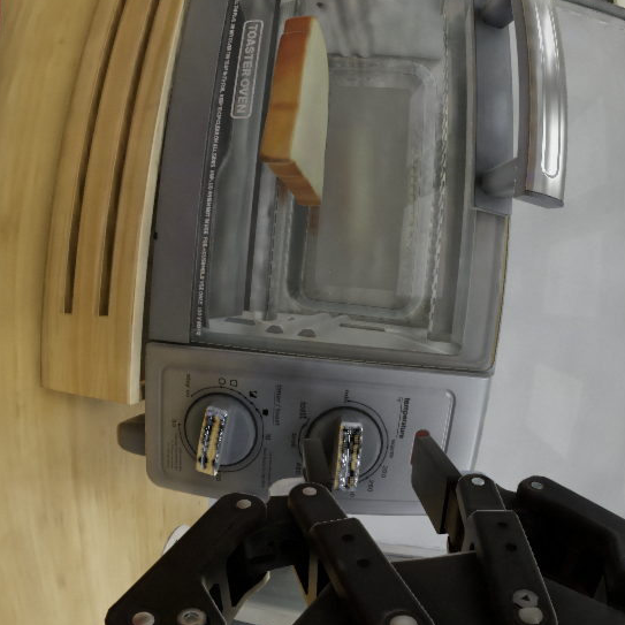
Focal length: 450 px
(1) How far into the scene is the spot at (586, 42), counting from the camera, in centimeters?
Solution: 58.9 cm
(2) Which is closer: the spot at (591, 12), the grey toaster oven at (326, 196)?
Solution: The grey toaster oven at (326, 196)
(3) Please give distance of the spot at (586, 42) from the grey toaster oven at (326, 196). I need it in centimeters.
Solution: 75.0 cm
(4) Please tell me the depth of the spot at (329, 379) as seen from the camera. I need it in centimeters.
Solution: 20.5 cm
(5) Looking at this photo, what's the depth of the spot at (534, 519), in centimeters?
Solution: 11.0 cm
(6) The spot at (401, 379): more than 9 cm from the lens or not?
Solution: Yes
